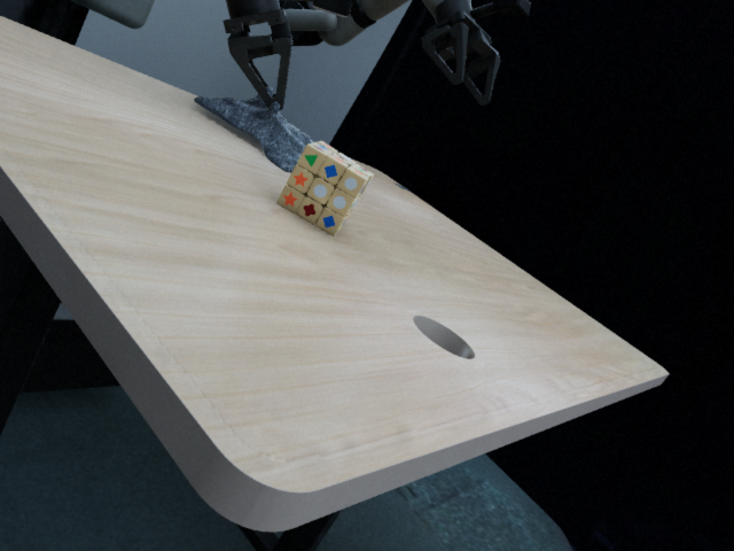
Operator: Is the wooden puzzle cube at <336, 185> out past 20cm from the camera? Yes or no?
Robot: Yes.
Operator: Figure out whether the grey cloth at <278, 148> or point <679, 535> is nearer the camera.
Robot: grey cloth at <278, 148>
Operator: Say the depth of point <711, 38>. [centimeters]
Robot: 172.9
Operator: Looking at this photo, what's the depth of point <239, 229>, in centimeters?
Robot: 40.5
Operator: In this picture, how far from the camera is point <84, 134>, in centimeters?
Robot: 40.7
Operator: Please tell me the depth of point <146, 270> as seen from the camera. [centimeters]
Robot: 28.1
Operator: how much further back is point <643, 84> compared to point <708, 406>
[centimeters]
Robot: 29.6
